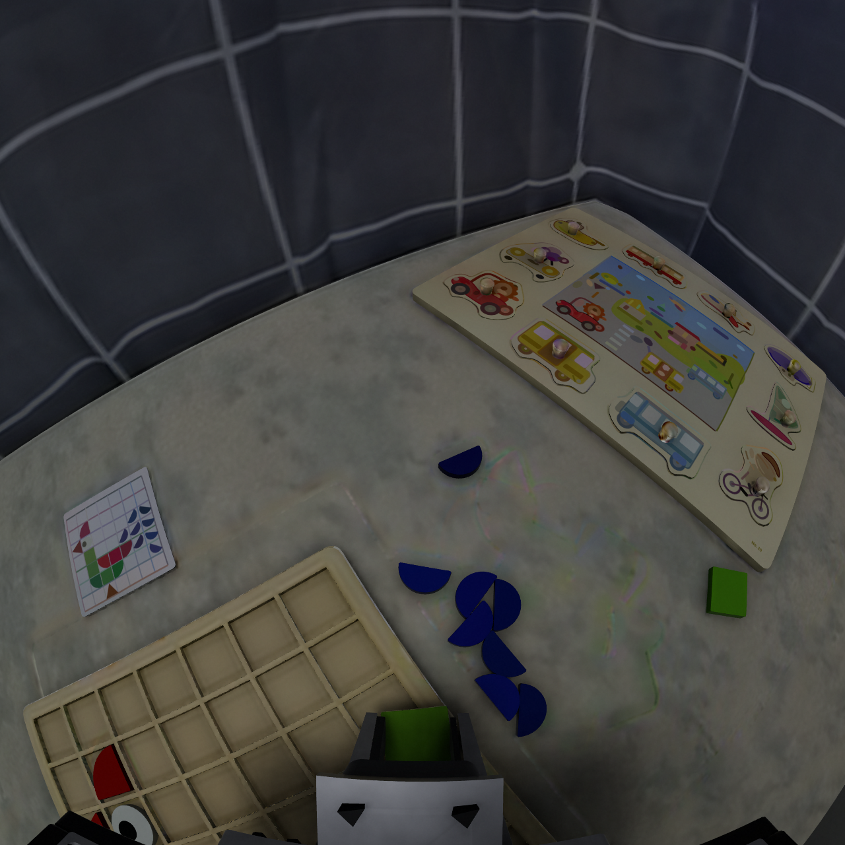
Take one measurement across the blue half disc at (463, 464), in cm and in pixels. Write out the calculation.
Physical size: about 2.2 cm
Edges: (443, 473), (481, 457)
Size in pixels = sqrt((481 - 443)^2 + (473 - 457)^2) = 41 px
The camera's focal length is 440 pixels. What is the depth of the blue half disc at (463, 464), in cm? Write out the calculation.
Distance from the camera = focal length * physical size / size in pixels = 440 * 2.2 / 41 = 23.6 cm
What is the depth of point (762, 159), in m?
0.25
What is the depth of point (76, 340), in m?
0.23
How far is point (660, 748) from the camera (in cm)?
14.2
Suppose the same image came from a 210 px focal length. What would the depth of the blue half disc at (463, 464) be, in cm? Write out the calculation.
Distance from the camera = focal length * physical size / size in pixels = 210 * 2.2 / 41 = 11.3 cm
